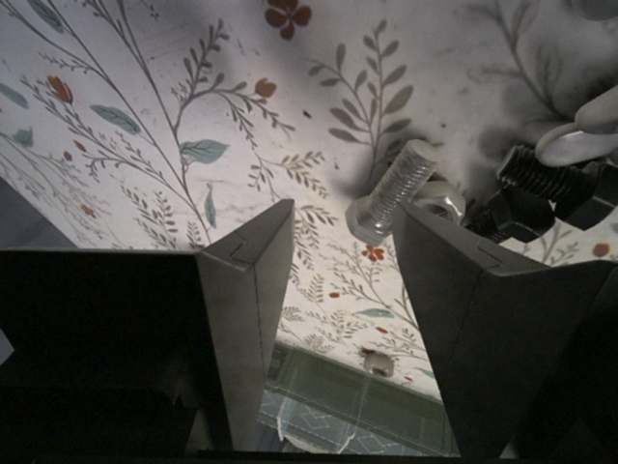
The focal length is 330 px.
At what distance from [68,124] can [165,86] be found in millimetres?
96

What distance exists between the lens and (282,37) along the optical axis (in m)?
0.125

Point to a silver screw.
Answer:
[373,213]

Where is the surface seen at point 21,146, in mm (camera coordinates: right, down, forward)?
(-216, -64, 248)

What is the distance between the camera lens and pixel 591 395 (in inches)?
1.76

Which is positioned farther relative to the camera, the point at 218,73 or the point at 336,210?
the point at 336,210

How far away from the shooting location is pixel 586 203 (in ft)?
0.351

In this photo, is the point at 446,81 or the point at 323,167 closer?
the point at 446,81

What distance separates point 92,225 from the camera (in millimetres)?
306

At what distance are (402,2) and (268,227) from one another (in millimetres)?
85

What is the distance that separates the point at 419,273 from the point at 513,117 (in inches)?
2.86

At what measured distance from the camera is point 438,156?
5.10 inches

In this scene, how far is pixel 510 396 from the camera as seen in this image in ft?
0.184

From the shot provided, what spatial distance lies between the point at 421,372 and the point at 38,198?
1.251 feet

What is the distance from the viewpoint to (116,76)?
0.167 meters

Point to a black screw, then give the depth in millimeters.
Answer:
[582, 208], 109 millimeters

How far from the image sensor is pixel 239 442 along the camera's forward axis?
0.064 m

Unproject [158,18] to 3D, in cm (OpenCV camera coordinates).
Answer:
(-6.2, -8.8, 13.7)

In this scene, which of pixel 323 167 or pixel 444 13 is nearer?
pixel 444 13
